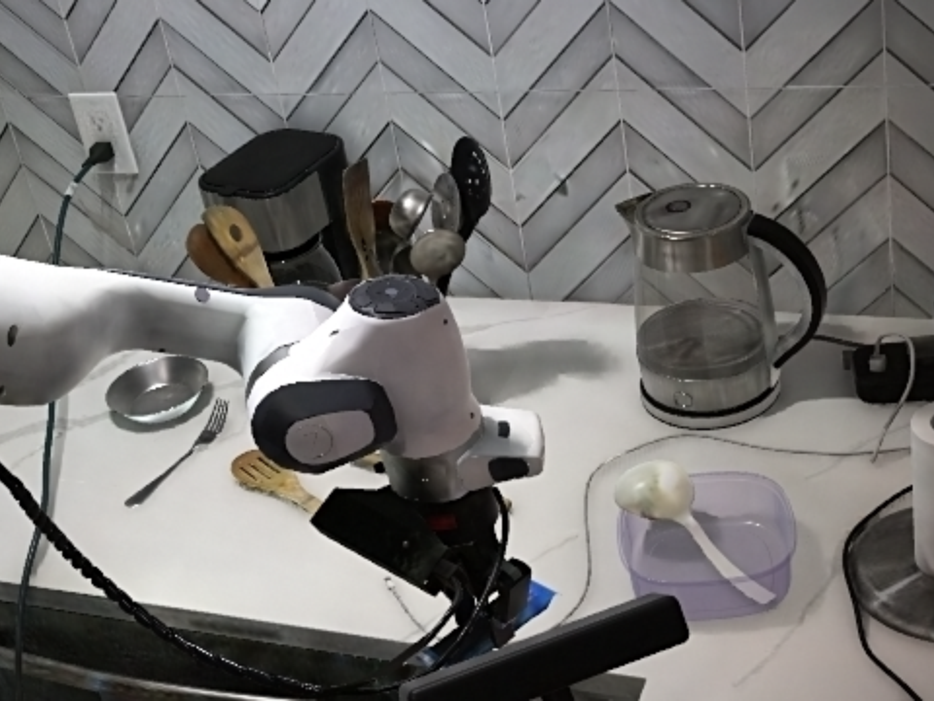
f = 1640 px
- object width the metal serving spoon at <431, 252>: 0.06 metres
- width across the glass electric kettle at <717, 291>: 0.20 metres
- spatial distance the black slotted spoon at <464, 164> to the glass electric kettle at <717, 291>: 0.30 metres
